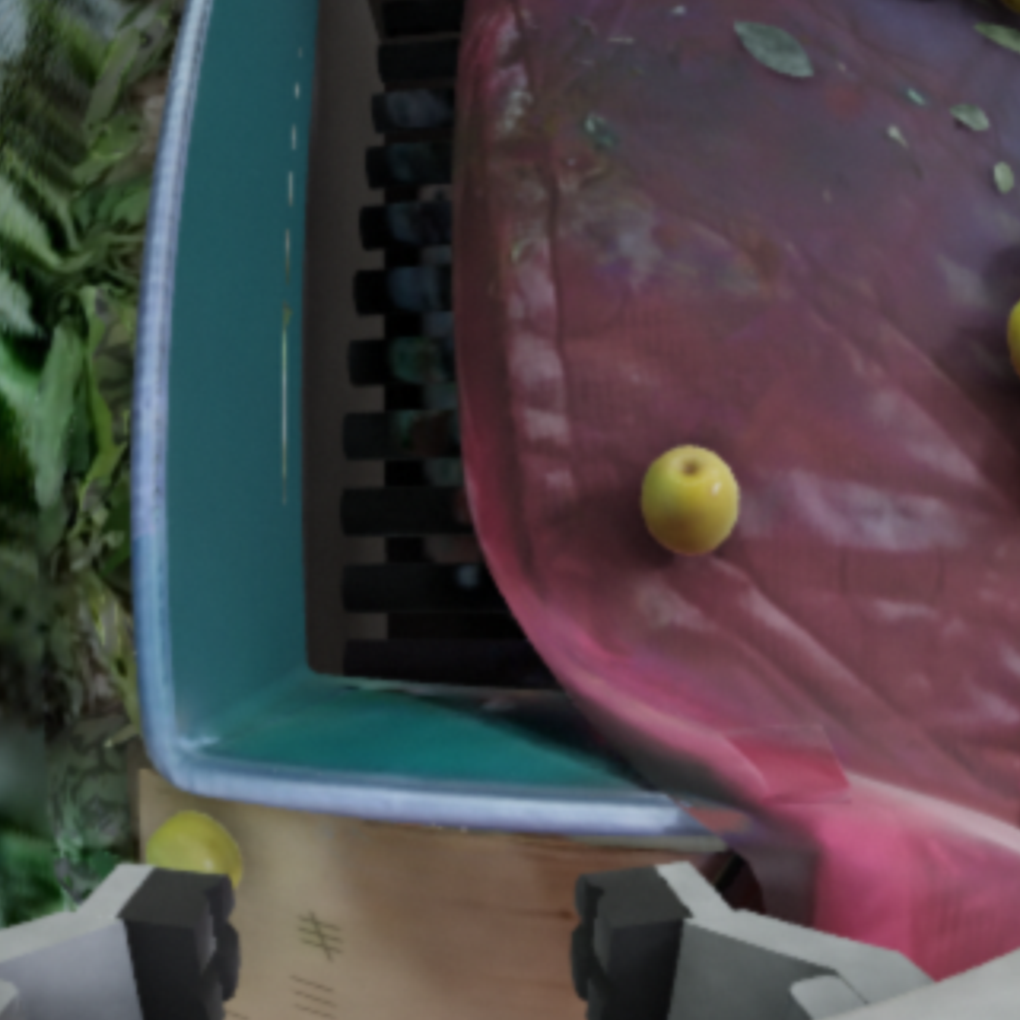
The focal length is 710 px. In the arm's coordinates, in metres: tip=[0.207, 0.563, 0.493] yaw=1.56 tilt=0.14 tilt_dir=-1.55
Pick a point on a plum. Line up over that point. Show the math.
Plum: at (697, 519)
Spot straight below the gripper: (492, 610)
Gap right in the picture: about 0.062 m
Gap up in the picture: about 0.056 m
Picture right, in the arm's axes = (cos(yaw), sin(yaw)) = (cos(1.56), sin(1.56)) = (0.011, 1.000)
Picture up, in the arm's axes = (-sin(yaw), cos(yaw)) = (-1.000, 0.011)
Move = gap right * picture right + gap up * picture up = 0.062 * (0.011, 1.000) + 0.056 * (-1.000, 0.011) = (-0.055, 0.063) m
New position = tip + move = (0.207, 0.563) + (-0.055, 0.063) = (0.152, 0.626) m
Length of the move = sqrt((-0.055)^2 + 0.063^2) = 0.084 m
Lined up already (within 0.02 m)? 0.084 >= 0.02, so no
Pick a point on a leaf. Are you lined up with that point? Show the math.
Leaf: at (109, 68)
Spot straight below the gripper: (492, 610)
Gap right in the picture: about -0.162 m
Gap up in the picture: about 0.270 m
Picture right, in the arm's axes = (cos(yaw), sin(yaw)) = (cos(1.56), sin(1.56)) = (0.011, 1.000)
Picture up, in the arm's axes = (-sin(yaw), cos(yaw)) = (-1.000, 0.011)
Move = gap right * picture right + gap up * picture up = -0.162 * (0.011, 1.000) + 0.270 * (-1.000, 0.011) = (-0.272, -0.159) m
New position = tip + move = (0.207, 0.563) + (-0.272, -0.159) = (-0.065, 0.404) m
Length of the move = sqrt((-0.272)^2 + (-0.159)^2) = 0.315 m
Lined up (within 0.02 m)? 0.315 >= 0.02, so no
